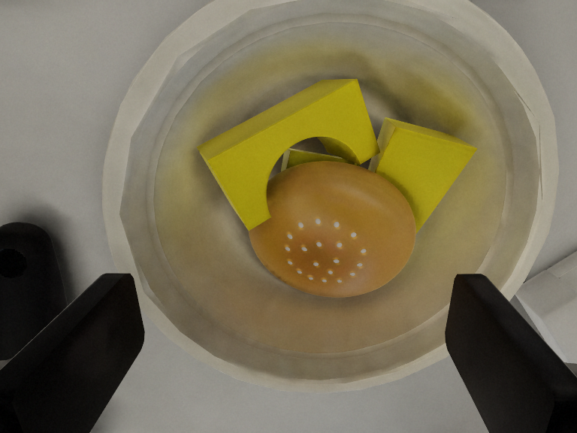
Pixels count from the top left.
Q: need distance the yellow arch block at [285, 122] to the spot at pixel [111, 88]
A: About 8.7 cm.
Q: the spot at pixel [164, 428] further from lens than the toy bun at [354, 231]
True or false?
A: True.
Q: How far into the scene is the yellow arch block at [285, 122], counting from the camera?
A: About 12.0 cm.
Q: which one is more distant the spot at pixel [406, 404] or the spot at pixel [347, 219]
A: The spot at pixel [406, 404].
Q: Is the distance from the camera to the spot at pixel [274, 39] greater than the distance to the spot at pixel [319, 65]? True or false?
A: False.
